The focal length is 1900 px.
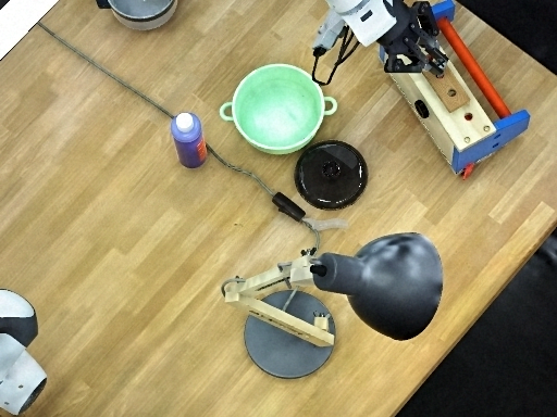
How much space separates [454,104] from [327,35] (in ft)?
0.810

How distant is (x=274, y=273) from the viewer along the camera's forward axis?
2750mm

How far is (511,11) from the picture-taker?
408.6 centimetres

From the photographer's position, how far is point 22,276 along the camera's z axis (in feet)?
10.293

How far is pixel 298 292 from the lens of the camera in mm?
3101

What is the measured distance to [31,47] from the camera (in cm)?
327.1

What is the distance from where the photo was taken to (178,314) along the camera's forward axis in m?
3.106

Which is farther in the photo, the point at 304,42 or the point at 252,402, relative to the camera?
the point at 304,42

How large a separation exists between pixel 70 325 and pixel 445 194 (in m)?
0.657

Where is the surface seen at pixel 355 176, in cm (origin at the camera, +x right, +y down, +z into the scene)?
(12.8, -5.3, 315.4)

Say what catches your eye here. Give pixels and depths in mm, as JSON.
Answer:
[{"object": "blue bottle", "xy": [186, 153], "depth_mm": 3116}, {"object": "wooden toy", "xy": [467, 149], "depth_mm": 3069}, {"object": "black pot lid", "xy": [326, 186], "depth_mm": 3149}, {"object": "wooden block", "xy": [438, 88], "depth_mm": 3075}, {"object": "green dish", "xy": [293, 99], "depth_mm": 3217}, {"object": "desk lamp", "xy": [299, 342], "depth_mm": 3074}]

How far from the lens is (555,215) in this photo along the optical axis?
3.135 meters

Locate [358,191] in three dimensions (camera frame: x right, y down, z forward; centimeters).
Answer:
(13.3, -2.8, 314.9)

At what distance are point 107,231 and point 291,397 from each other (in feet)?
1.372

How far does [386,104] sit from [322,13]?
7.96 inches

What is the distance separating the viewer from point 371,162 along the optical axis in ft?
10.427

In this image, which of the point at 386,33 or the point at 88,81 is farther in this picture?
the point at 88,81
